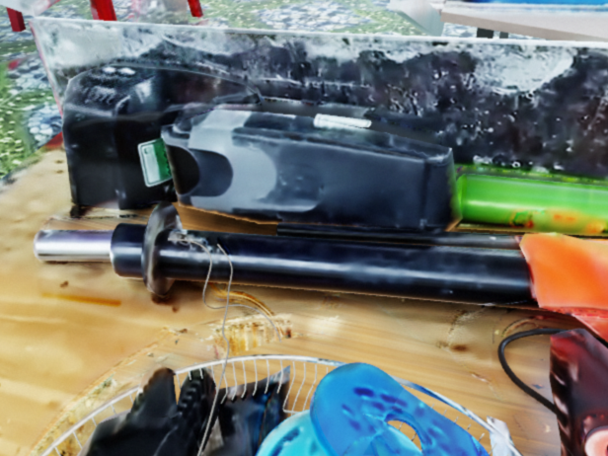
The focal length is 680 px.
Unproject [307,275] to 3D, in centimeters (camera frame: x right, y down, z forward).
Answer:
(0.3, 4.4, 62.6)

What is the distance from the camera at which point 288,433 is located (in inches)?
16.40

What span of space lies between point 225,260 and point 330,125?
0.166 m

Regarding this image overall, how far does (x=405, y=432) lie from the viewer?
0.525 meters

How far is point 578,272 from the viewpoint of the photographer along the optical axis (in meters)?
0.572

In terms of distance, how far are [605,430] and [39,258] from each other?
1.769ft

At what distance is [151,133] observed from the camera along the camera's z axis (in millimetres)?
749

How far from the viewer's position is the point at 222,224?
761 mm

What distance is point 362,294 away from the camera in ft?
2.159

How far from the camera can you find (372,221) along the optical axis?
676 mm

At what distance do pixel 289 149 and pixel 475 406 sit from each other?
0.292 meters

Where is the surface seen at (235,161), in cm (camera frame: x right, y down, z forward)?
(-6.9, -6.7, 68.8)

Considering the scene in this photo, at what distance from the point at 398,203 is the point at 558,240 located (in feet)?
0.496

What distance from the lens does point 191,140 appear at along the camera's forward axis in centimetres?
69.5

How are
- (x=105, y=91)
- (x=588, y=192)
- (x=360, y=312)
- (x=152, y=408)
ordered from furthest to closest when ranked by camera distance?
(x=105, y=91) → (x=588, y=192) → (x=360, y=312) → (x=152, y=408)

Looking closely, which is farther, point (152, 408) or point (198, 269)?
point (198, 269)

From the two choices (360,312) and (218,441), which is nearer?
(218,441)
